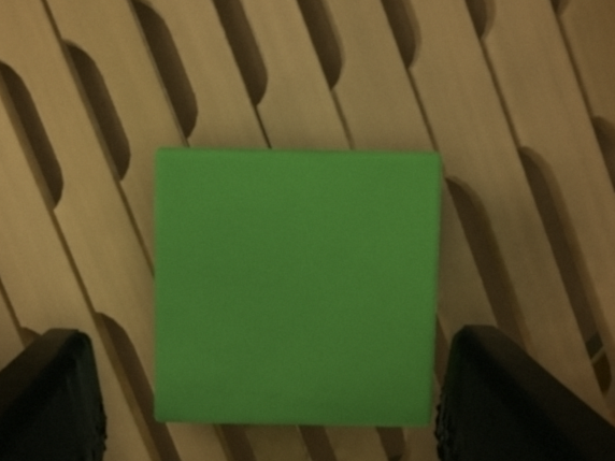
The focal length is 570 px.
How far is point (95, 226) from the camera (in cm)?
10.0
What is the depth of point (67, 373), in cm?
6.7
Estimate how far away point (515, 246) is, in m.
0.100
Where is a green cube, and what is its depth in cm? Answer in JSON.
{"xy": [325, 329], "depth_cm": 6.7}
